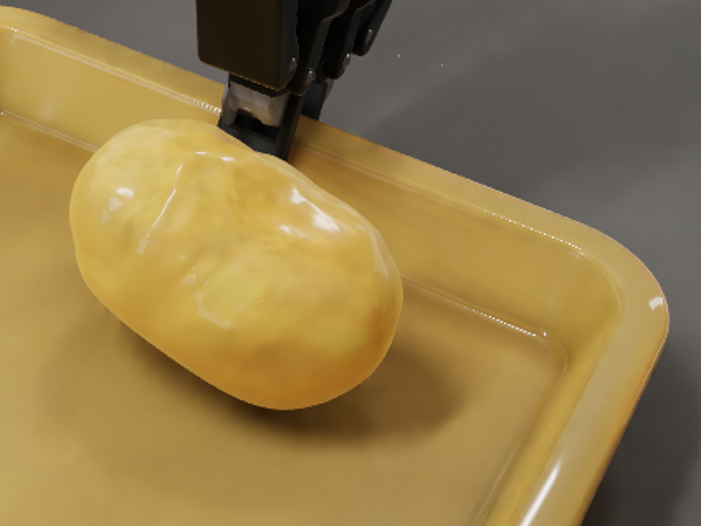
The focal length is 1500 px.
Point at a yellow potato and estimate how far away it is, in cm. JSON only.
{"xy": [192, 268], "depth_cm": 37.5}
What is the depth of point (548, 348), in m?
0.445
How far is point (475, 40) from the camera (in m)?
0.606
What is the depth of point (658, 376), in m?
0.464
